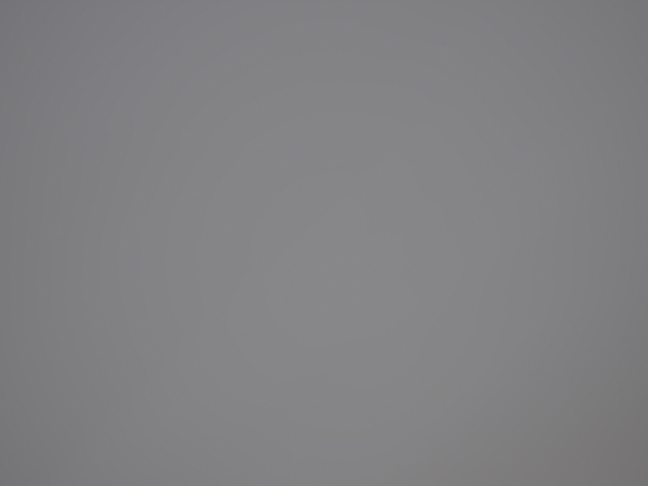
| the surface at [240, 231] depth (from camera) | 30.0 cm. |
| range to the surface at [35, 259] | 28.2 cm. |
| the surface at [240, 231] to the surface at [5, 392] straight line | 3.5 cm. |
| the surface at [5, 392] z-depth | 29.3 cm. |
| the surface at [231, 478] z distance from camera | 33.0 cm. |
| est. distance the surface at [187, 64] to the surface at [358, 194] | 4.0 cm. |
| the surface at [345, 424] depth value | 33.8 cm. |
